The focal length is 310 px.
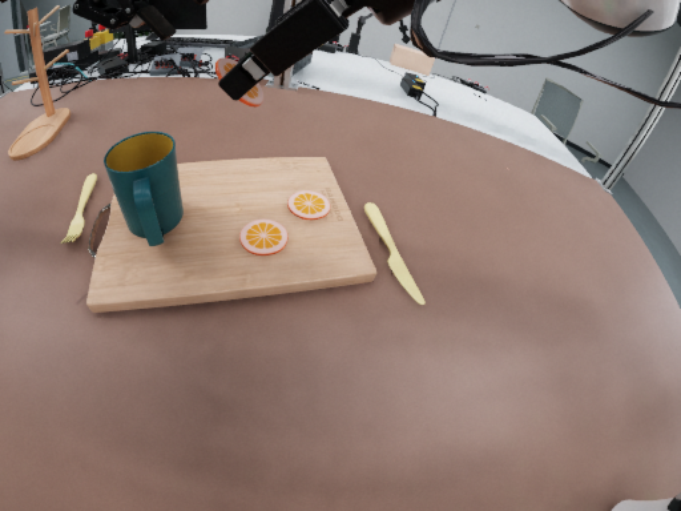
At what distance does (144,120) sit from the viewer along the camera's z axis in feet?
1.686

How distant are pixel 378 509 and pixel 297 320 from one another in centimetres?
20.4

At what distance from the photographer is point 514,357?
1.100 ft

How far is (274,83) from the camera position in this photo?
0.689 metres

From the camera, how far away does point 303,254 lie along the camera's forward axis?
0.349 metres

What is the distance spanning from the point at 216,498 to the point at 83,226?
0.368m

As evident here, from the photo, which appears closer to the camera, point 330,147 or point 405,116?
point 330,147

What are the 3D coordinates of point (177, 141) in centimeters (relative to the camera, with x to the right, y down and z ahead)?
(-29.2, -20.4, 48.0)

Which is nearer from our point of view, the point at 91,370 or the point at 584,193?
the point at 91,370

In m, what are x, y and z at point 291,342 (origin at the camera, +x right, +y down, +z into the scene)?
(-0.048, 0.086, 0.298)

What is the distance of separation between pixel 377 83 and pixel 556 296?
0.841 metres

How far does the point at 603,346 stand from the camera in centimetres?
37.4

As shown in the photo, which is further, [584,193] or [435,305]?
[584,193]

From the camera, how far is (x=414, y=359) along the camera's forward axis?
312 millimetres

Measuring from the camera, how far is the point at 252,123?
56.1 cm

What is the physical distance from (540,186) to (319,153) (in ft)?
1.876

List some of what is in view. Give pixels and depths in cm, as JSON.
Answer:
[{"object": "wooden mug tree", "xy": [37, 141], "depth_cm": 40.4}, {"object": "wooden cutting board", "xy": [146, 277], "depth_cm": 28.4}, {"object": "light brown box", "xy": [415, 60], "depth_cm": 112.9}, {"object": "teal cup", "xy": [132, 174], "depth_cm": 24.5}]

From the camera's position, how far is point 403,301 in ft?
1.179
